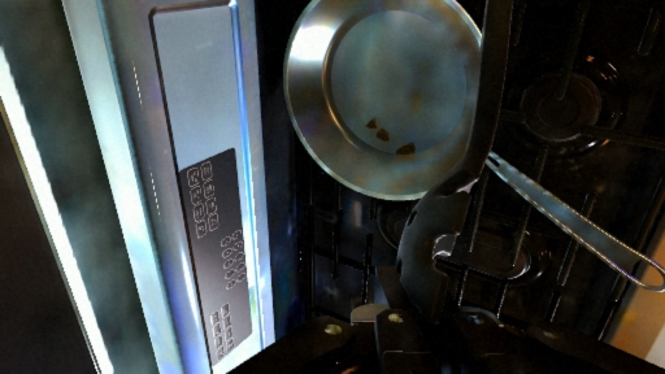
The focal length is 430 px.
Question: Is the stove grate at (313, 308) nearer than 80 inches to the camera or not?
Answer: Yes.

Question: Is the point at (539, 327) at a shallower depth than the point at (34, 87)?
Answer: Yes.

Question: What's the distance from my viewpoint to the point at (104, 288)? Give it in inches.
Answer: 24.3 inches.

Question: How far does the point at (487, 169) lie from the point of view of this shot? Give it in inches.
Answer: 21.3 inches.

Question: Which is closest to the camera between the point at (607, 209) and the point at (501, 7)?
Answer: The point at (501, 7).

